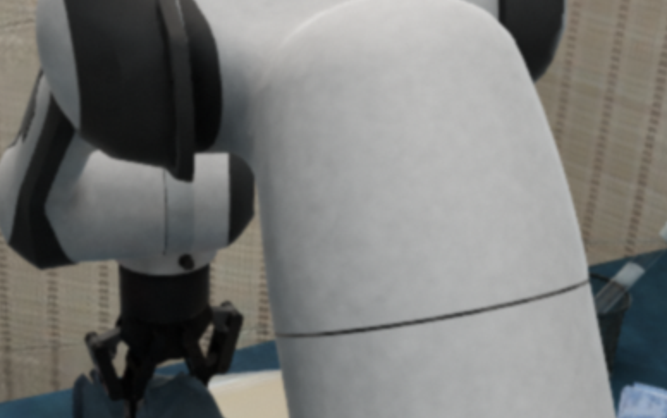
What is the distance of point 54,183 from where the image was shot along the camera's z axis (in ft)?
2.526

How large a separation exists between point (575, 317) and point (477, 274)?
41 millimetres

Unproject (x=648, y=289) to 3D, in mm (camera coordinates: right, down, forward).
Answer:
(378, 97, 1514)

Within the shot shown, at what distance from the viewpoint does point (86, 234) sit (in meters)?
0.833

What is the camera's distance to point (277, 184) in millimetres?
408

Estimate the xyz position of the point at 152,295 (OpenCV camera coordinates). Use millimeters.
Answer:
(-145, 69, 984)

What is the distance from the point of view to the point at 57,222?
0.818 metres

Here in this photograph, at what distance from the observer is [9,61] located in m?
1.364

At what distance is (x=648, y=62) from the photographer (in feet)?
5.237

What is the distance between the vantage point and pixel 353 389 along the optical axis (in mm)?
389

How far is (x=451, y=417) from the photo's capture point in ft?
1.246

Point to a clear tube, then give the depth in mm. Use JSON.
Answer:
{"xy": [621, 281], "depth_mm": 1297}
